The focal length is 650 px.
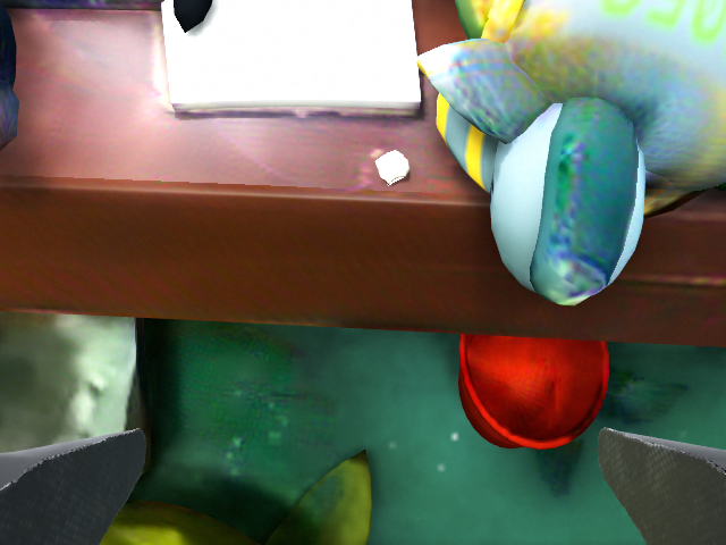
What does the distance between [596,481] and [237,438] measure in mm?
453

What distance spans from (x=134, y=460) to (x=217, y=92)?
170 mm

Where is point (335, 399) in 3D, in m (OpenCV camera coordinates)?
(-0.036, 0.166, 0.847)

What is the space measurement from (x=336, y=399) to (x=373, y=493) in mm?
127

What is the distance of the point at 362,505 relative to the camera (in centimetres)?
74.2

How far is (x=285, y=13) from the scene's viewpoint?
0.858ft

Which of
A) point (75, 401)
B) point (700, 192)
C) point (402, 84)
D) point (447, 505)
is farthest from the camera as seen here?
point (447, 505)

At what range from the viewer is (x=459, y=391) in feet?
2.725

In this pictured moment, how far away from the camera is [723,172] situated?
0.647 feet

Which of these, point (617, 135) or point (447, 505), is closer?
point (617, 135)

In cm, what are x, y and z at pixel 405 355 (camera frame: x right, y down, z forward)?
(5.7, 11.2, 87.2)

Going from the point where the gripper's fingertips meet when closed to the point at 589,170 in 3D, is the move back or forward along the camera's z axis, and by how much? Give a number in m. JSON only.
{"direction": "forward", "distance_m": 0.051}

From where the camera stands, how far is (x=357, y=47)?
0.254 metres

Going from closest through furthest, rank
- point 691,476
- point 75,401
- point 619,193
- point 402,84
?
point 691,476, point 619,193, point 402,84, point 75,401

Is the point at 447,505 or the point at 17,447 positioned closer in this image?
the point at 17,447

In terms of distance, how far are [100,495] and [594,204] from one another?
13.2 cm

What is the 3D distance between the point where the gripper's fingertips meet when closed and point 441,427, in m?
0.741

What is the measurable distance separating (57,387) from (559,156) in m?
0.690

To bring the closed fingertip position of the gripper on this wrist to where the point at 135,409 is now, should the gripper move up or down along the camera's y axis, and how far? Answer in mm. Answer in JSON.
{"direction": "down", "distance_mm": 121}

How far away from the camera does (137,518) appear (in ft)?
1.657

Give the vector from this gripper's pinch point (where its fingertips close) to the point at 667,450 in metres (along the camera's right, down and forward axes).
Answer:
(0.039, -0.006, -0.031)

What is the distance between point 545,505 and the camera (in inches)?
31.23

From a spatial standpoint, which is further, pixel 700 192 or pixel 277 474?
pixel 277 474

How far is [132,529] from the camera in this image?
491 millimetres

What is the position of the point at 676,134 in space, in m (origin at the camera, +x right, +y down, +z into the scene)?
(0.089, -0.039, 0.184)

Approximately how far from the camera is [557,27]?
183mm

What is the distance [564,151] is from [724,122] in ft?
0.161
